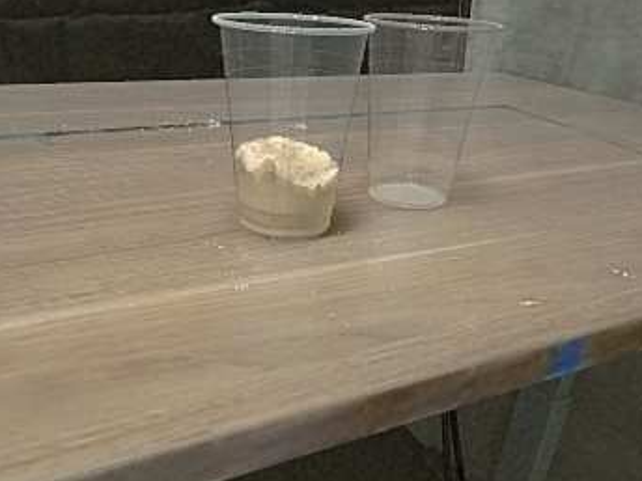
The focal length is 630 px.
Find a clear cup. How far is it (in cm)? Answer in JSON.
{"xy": [292, 64], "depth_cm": 33.6}
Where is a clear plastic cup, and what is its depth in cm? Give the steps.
Pixel: (404, 166)
Endpoints: (425, 208), (434, 17)
Span in pixels = sqrt((434 - 425)**2 + (208 - 17)**2) = 191 px
Actual span ~ 14.4 cm
Distance from the camera = focal length * actual span / span in pixels = 630 * 14.4 / 191 = 47.5 cm
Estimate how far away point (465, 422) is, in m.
1.38
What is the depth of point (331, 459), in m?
1.50
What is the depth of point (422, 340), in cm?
30.2
